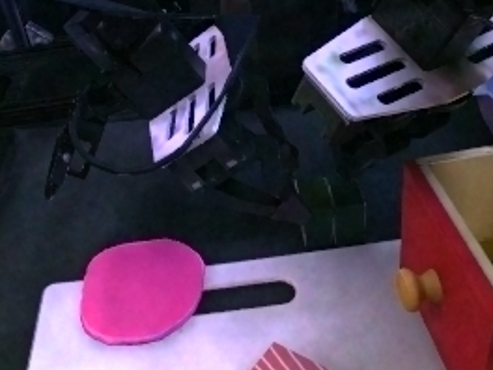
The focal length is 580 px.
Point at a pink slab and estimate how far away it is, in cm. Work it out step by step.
Pixel: (129, 286)
Opposite edges: (82, 292), (201, 292)
Apparent size = 201 - 82 = 119 px
Actual size: about 8.5 cm
Distance from the camera = focal length * actual size / apparent size = 580 * 8.5 / 119 = 41.4 cm
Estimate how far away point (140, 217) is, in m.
0.485
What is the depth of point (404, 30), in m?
0.310
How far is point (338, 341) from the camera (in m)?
0.356
